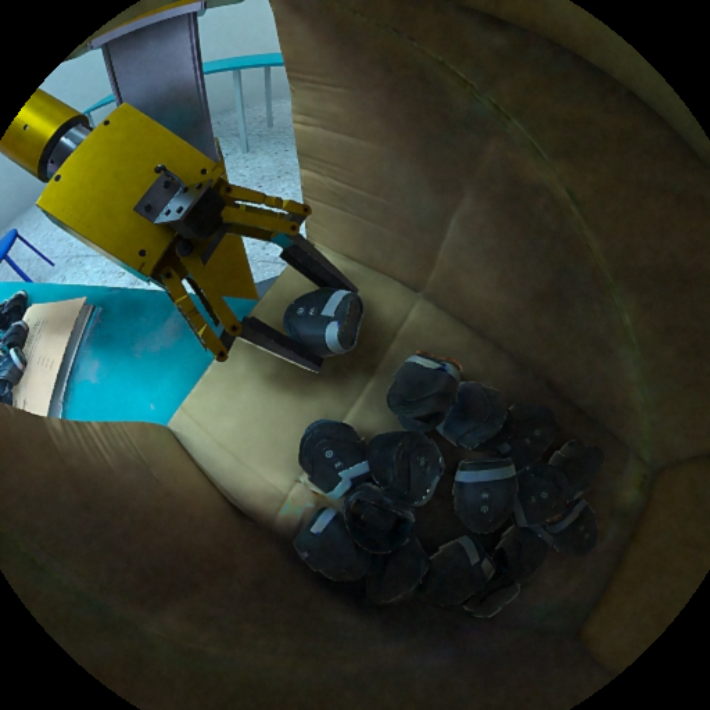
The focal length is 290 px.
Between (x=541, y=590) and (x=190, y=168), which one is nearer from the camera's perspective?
(x=190, y=168)

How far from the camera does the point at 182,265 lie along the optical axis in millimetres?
144

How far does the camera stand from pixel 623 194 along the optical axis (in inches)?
3.26

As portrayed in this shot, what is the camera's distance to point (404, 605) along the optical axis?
0.180 meters

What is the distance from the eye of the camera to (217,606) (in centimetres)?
9.7

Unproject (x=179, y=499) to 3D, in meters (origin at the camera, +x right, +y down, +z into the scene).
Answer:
(-0.124, 0.103, 0.158)

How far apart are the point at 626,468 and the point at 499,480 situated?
0.223m

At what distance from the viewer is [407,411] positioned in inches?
7.81

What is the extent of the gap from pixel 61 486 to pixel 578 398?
408 mm

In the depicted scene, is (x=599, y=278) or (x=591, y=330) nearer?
(x=599, y=278)

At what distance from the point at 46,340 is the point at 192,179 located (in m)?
0.355

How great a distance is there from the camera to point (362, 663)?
0.099 metres

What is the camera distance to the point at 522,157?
0.106 meters

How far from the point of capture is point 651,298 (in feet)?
0.374

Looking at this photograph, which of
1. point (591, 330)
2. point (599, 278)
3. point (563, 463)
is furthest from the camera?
point (563, 463)

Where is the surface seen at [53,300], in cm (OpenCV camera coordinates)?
(-49.3, -9.0, 27.3)

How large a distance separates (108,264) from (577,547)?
6.664ft
